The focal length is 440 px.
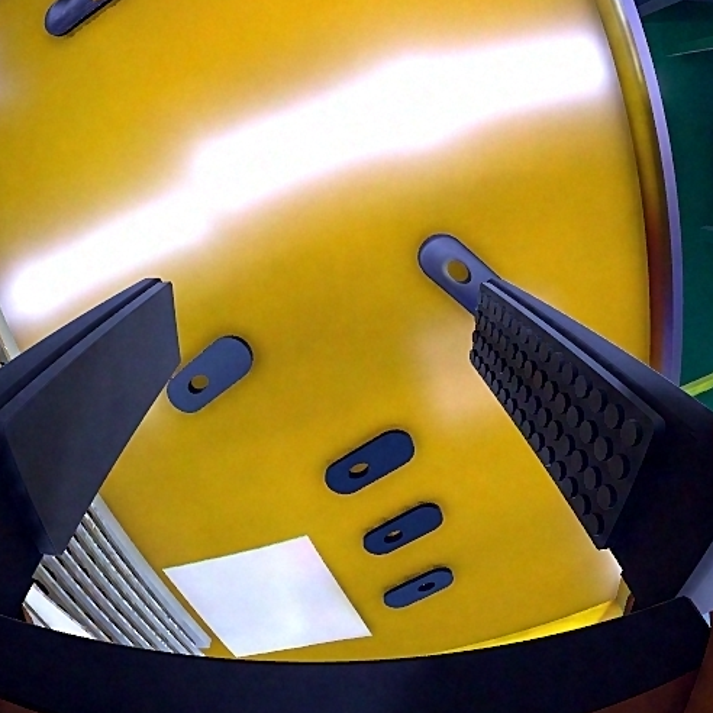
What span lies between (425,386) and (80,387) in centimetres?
19.6

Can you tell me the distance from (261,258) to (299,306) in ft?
0.098

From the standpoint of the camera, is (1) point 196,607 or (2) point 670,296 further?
(1) point 196,607

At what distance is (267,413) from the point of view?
0.781 feet

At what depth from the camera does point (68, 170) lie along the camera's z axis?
182 millimetres

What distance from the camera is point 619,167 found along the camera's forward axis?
189 millimetres

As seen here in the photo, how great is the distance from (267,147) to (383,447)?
166mm

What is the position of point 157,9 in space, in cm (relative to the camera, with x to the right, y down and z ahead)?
(-9.5, -17.0, 15.4)

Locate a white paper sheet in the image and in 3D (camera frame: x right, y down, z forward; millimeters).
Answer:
(287, 594), at (-51, 180, 298)

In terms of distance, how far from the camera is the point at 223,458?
25.0 centimetres

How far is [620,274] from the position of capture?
21.1cm

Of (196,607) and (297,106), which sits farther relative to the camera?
(196,607)

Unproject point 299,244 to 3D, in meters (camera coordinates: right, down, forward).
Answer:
(-0.027, -0.053, 0.204)

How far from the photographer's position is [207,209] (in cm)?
19.5

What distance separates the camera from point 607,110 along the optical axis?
0.177 m

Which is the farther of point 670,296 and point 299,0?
point 670,296

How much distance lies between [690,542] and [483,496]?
0.804ft

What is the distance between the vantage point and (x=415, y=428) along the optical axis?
244 mm
